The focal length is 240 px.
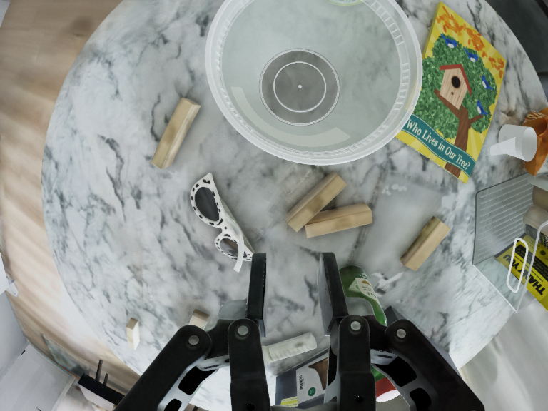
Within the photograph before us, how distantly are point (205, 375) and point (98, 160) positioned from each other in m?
0.299

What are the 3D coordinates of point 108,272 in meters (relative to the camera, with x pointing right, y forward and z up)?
(-0.269, 0.325, -0.108)

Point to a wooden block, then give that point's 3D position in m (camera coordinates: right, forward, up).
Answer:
[424, 247], at (0.195, 0.274, -0.055)

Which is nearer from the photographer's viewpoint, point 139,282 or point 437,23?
point 437,23

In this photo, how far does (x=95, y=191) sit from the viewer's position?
27.6cm

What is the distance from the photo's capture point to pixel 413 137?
0.771 feet

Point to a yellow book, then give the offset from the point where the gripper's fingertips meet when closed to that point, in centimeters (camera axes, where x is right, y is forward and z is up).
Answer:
(462, 127), offset (22.1, 10.0, 12.5)

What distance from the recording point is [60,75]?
841 millimetres

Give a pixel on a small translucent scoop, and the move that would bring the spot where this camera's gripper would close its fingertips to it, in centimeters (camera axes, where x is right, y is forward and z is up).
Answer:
(511, 138), offset (29.3, 7.2, 11.6)

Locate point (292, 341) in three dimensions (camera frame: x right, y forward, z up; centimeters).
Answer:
(2.8, 33.7, -21.0)

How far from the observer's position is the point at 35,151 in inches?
38.98

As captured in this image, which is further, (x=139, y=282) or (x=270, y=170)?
(x=139, y=282)

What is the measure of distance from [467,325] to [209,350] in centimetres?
55.6

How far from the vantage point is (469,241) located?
288 millimetres

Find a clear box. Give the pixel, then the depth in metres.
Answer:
(497,212), 0.218 metres

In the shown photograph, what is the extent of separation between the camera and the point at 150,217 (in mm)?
287

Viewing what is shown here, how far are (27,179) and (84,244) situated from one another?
1587 mm

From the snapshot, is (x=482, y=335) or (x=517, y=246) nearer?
(x=517, y=246)

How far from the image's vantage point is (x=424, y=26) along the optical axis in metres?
0.193

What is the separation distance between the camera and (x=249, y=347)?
75 mm

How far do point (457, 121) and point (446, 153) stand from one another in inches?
1.67
